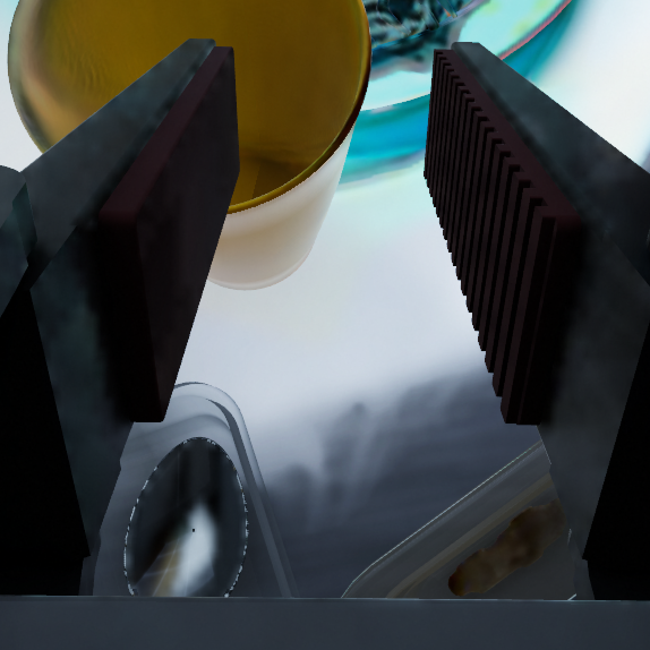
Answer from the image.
(1) Pixel <476, 15> from the metal spoon located at <197, 498>, distance?
Solution: 196 mm
(2) Need depth of the metal spoon located at <197, 498> from the camera.
Solution: 246 mm
(3) how far away is pixel <110, 90> from the camera in this shot
Solution: 191 mm
(4) For this image, determine the depth of pixel <511, 293>.
Solution: 66 mm
(5) Please compare pixel <340, 77> and pixel <463, 168> and say which is nearer to the camera.
Solution: pixel <463, 168>
(6) Is pixel <476, 15> less than 100 mm out from the lens?
Solution: nope
